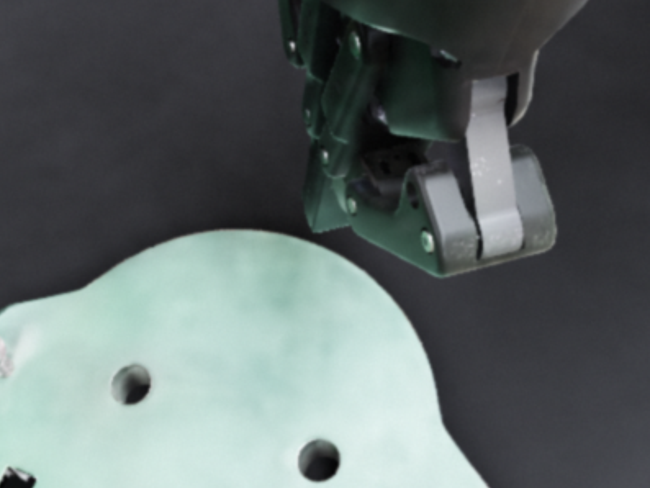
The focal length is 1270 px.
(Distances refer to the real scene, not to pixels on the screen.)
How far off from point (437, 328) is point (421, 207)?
0.198 metres

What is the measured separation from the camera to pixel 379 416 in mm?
421

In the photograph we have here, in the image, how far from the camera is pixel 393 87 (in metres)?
0.270

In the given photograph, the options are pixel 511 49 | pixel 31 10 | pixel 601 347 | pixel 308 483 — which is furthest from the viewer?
pixel 31 10

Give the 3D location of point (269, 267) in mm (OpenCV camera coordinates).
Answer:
(-20, 8, 448)

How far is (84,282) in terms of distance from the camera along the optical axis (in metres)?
0.476

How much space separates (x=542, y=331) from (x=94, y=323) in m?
0.158

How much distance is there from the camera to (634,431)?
1.421ft

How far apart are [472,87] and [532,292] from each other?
0.221 meters

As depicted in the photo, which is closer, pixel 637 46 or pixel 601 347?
pixel 601 347

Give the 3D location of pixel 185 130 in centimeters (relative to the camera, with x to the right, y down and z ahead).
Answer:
(-5.5, -4.5, 50.1)

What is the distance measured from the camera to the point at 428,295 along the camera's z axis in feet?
1.513

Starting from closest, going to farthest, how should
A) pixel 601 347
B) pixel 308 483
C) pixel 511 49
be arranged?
pixel 511 49 → pixel 308 483 → pixel 601 347

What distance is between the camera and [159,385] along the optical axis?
433 millimetres

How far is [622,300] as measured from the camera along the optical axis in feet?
1.487

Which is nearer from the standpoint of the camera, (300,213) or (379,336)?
(379,336)

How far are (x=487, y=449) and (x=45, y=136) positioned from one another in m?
0.214

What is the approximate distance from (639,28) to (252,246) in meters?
0.178

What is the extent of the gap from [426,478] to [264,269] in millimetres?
93

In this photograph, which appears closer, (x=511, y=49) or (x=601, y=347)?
(x=511, y=49)

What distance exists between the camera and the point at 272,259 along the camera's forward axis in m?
0.449

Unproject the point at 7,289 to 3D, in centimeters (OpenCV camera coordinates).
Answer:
(-12.1, 1.7, 47.8)

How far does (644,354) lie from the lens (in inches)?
17.49
